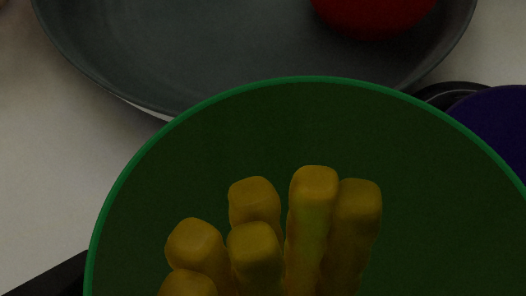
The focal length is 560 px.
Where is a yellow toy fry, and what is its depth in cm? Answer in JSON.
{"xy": [362, 211], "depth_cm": 12.1}
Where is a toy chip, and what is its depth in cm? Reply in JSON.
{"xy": [255, 244], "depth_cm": 11.7}
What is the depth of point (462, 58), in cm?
32.0
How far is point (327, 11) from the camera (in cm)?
30.1
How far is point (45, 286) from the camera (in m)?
0.086
